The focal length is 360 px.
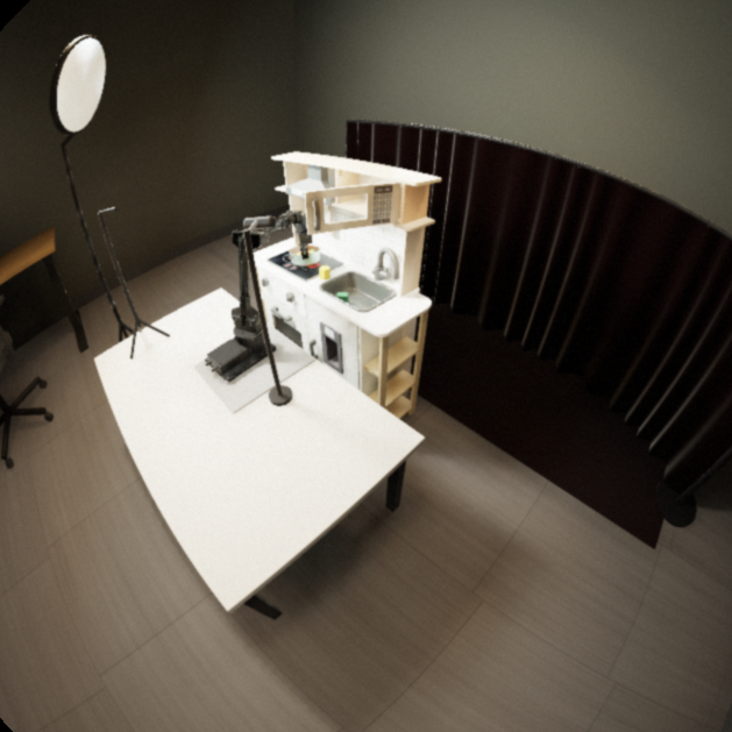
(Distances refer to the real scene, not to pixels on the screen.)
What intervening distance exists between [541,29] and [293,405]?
2.239 m

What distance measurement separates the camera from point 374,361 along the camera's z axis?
1.218 metres

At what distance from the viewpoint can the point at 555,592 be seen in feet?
3.002

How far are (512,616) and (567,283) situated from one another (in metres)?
1.398

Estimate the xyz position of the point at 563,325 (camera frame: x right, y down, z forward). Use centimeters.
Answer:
(99.0, -21.1, 160.4)

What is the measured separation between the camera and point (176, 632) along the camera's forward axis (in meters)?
0.827

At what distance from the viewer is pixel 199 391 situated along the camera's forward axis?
3.370ft

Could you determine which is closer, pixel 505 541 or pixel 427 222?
pixel 427 222

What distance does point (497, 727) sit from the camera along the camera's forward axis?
60.6 cm

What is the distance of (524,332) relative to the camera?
1832 millimetres

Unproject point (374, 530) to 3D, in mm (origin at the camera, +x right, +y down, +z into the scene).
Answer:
(22, 561, 1139)

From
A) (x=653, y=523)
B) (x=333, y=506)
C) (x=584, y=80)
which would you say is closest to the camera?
(x=333, y=506)

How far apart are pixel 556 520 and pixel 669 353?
86.2 centimetres

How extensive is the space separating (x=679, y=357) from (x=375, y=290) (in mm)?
1302

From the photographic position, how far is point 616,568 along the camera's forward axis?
936 mm

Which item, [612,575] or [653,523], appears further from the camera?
[653,523]

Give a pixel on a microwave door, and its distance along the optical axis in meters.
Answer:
[342, 210], 0.914 meters

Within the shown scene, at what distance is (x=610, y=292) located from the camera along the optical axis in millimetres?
1327
